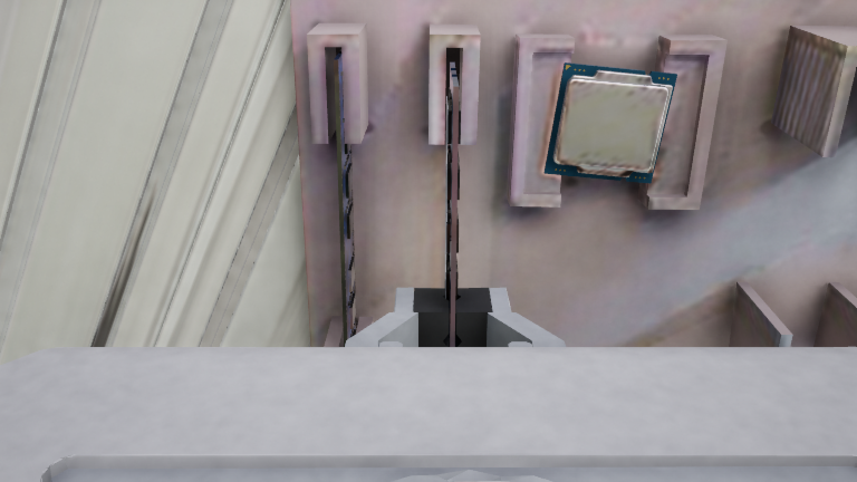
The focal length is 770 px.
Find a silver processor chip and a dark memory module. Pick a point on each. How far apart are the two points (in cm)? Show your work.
Silver processor chip: pixel (594, 144), depth: about 25.1 cm
Dark memory module: pixel (451, 287), depth: about 19.8 cm
Offset in the image plane: about 6.5 cm
Depth offset = 25.1 - 19.8 = 5.3 cm
Distance = sqrt(offset in the image plane^2 + depth offset^2) = sqrt(6.5^2 + 5.3^2) = 8.4 cm
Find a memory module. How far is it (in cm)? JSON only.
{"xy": [347, 250], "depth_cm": 25.7}
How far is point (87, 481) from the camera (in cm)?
13.2
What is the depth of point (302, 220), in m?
0.285
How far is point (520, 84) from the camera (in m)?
0.246
